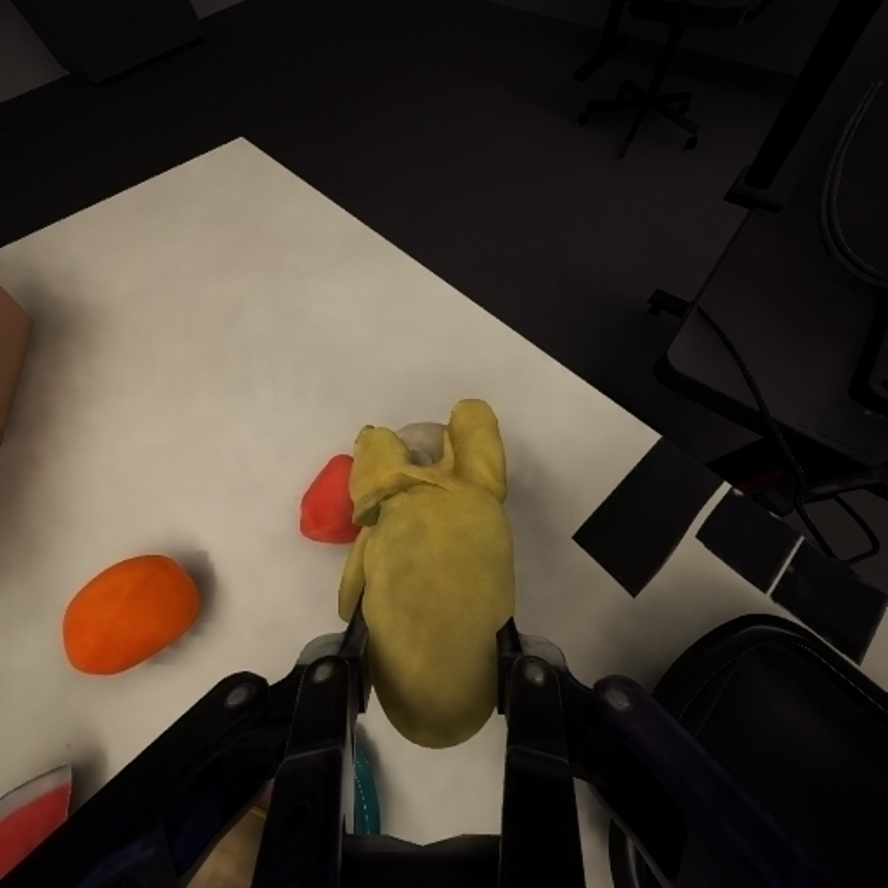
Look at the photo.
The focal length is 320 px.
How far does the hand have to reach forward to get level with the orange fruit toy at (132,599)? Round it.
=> 3 centimetres
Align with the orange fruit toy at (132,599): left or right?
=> Left
